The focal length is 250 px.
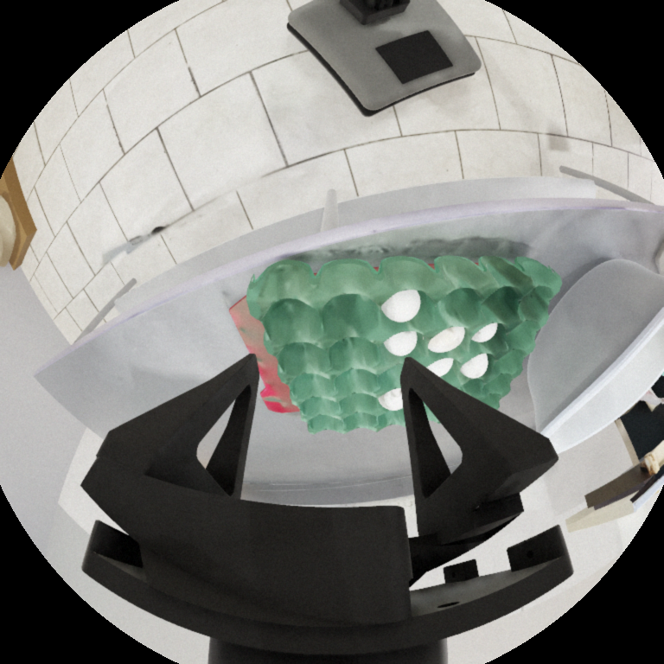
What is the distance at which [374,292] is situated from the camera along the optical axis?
0.675 ft

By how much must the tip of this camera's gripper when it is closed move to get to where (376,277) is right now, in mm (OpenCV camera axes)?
(38, -61, 87)

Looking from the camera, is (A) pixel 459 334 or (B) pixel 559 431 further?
(B) pixel 559 431

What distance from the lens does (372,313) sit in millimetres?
244

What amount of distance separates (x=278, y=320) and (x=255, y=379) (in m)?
0.149

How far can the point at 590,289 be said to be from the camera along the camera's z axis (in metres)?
0.201

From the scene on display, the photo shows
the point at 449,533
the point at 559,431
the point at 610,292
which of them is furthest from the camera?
the point at 559,431

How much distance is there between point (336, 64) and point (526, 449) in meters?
0.908

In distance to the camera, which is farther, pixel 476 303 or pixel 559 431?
pixel 559 431

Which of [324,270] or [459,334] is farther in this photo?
[459,334]

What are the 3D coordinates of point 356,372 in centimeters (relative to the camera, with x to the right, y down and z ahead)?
(3.2, 5.2, 32.2)

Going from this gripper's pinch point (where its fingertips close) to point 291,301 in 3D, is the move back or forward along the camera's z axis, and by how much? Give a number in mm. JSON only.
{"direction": "forward", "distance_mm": 141}

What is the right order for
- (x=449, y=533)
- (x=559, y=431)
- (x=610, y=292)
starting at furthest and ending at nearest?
(x=559, y=431), (x=610, y=292), (x=449, y=533)

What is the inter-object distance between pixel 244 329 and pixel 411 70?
85.1 centimetres

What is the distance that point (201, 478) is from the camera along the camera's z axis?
0.188 ft

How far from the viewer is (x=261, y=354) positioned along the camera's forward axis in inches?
13.22

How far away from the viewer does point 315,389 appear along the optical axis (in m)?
0.318

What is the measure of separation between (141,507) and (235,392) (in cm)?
5.7

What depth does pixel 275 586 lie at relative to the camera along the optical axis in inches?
0.94

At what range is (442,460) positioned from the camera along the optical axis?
0.088 m

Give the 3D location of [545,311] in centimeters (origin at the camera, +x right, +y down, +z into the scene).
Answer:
(24.9, -2.4, 21.9)

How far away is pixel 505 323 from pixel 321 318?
19.8cm

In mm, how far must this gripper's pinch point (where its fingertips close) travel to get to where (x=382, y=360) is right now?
159

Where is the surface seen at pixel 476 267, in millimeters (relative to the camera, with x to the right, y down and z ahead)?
(138, -61, 208)

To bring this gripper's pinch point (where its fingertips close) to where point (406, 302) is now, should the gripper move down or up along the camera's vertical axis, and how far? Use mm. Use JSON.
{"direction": "up", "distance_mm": 43}

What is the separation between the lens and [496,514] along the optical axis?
4.6cm

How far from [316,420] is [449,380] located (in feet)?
0.681
